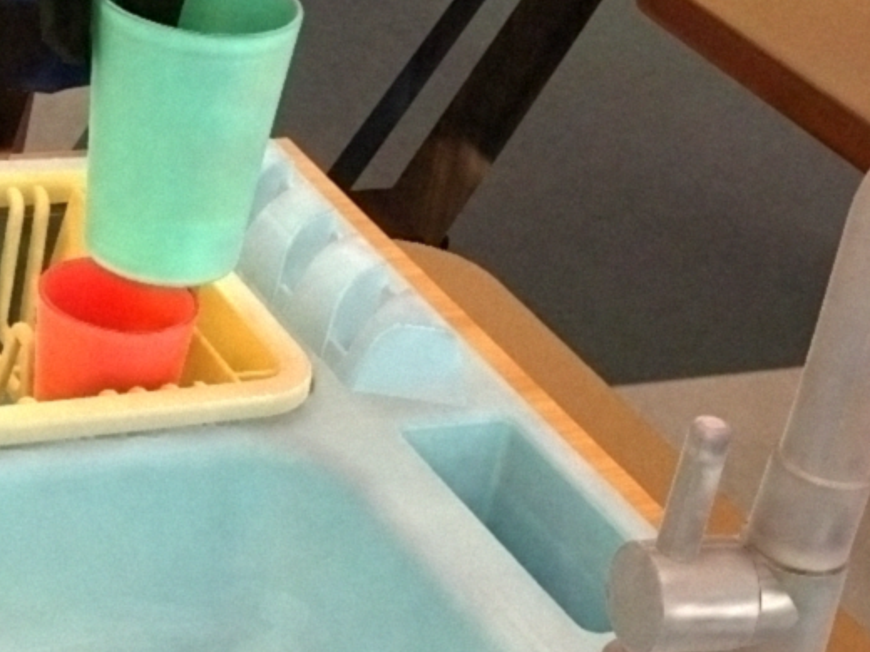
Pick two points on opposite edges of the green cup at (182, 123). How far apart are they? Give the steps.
Actual size ≈ 4.3 cm
Edges: (90, 118), (270, 128)
Apparent size = √((270 - 90)² + (128 - 118)²) = 180 px
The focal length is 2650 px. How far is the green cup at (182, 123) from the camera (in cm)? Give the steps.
Depth = focal length × actual size / apparent size = 2650 × 4.3 / 180 = 63.3 cm
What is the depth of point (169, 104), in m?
0.611
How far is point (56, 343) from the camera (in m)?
0.684
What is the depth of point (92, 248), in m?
0.643
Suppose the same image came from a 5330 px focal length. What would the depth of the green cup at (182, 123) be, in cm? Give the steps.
Depth = focal length × actual size / apparent size = 5330 × 4.3 / 180 = 127.3 cm
